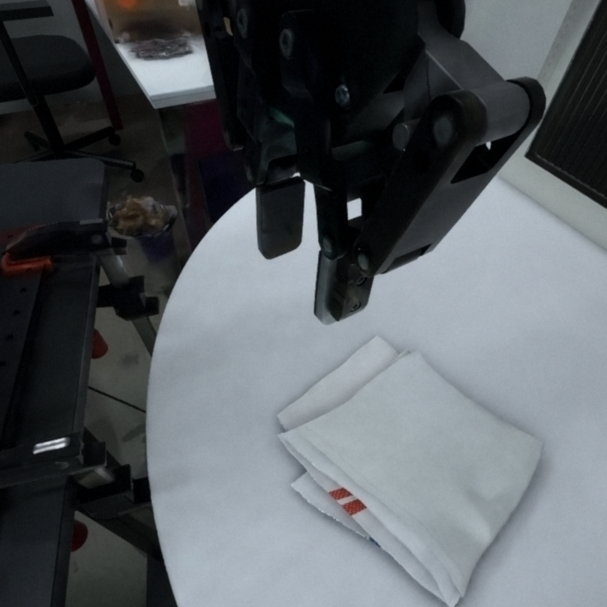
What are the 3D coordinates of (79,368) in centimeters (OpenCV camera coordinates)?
(-17.7, 5.1, 32.5)

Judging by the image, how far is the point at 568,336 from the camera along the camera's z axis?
43.8 centimetres

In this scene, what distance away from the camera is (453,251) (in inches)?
20.61

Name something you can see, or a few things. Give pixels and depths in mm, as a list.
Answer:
- white cloth (411, 483): 309 mm

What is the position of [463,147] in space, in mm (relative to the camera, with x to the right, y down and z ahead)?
(31, -30, 80)

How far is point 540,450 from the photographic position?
33.2 cm

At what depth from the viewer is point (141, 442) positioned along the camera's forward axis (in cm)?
108.2

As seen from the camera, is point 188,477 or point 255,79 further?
point 188,477

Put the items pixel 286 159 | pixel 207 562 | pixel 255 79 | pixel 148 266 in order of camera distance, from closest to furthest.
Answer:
pixel 255 79 < pixel 286 159 < pixel 207 562 < pixel 148 266

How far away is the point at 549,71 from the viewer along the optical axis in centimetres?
52.6

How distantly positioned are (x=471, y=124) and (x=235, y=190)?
163.2 cm

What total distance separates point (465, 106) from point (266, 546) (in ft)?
1.032

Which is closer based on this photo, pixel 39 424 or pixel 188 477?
pixel 39 424

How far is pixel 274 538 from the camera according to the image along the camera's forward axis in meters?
0.301

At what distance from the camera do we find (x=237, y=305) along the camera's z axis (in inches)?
17.71

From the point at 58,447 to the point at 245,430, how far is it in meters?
0.151

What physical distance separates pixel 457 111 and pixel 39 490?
12.47 inches

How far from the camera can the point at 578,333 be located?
442mm
